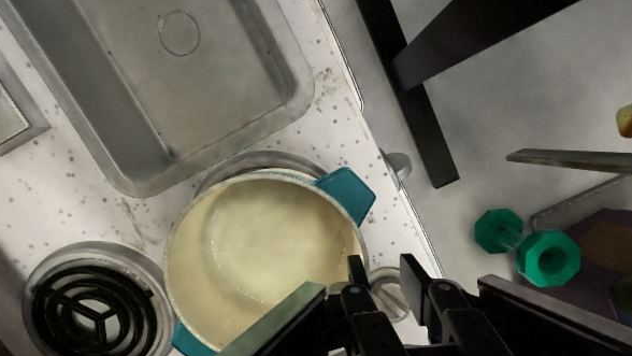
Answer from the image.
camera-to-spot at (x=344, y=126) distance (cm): 23.9
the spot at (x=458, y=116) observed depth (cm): 79.1
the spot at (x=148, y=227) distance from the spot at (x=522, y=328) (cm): 26.4
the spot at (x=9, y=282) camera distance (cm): 26.2
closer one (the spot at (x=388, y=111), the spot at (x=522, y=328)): spot at (x=522, y=328)
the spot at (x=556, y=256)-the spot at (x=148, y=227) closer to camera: spot at (x=148, y=227)
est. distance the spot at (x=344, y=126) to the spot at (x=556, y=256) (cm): 70.5
